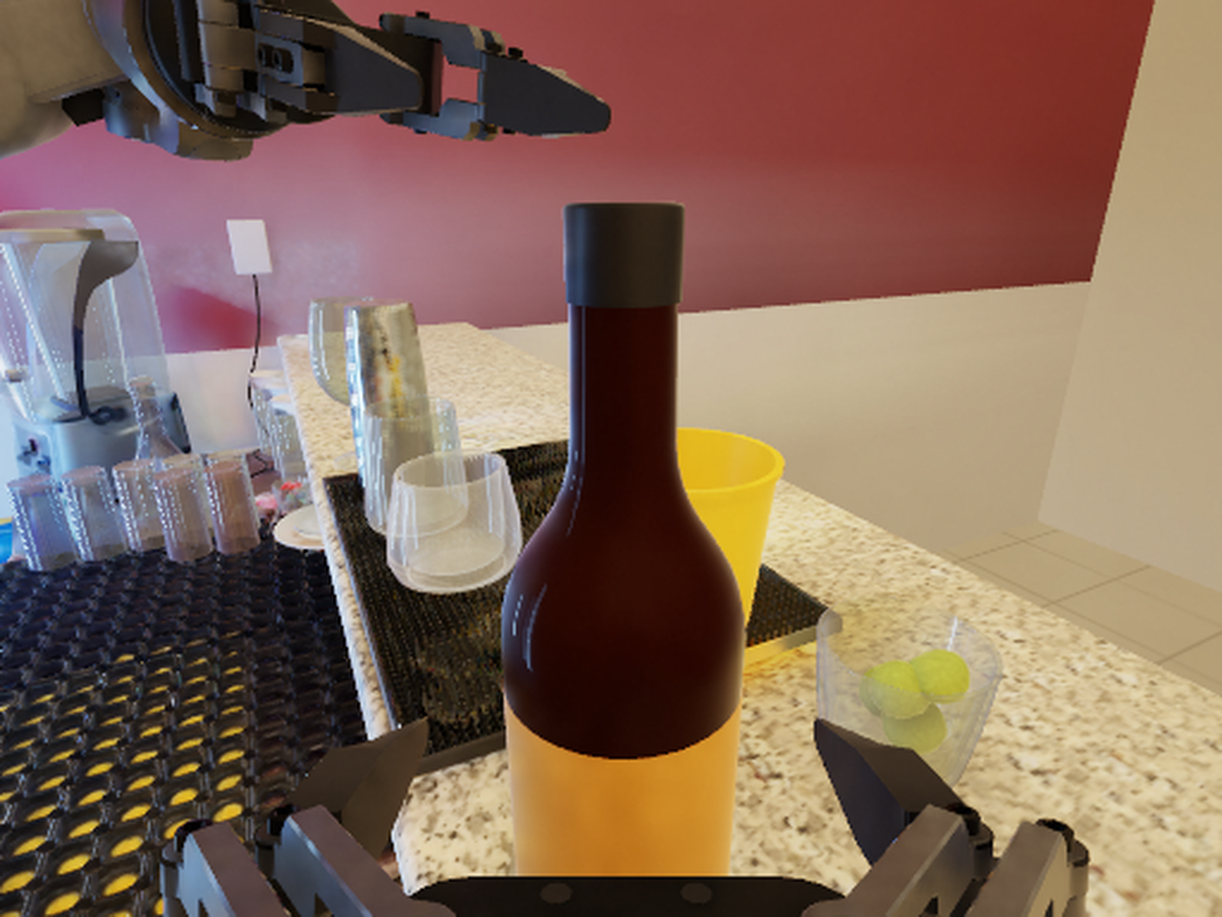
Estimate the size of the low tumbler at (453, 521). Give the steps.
Actual size ≈ 9.6 cm
Opposite edges: (386, 521), (519, 521)
Size in pixels = 519 − 386 = 133 px
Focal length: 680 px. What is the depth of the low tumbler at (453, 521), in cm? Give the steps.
Depth = focal length × actual size / size in pixels = 680 × 9.6 / 133 = 49.1 cm
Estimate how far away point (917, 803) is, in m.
0.124
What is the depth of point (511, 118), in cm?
22.6
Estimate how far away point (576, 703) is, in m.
0.181
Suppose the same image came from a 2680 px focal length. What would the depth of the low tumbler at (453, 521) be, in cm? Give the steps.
Depth = focal length × actual size / size in pixels = 2680 × 9.6 / 133 = 193.4 cm
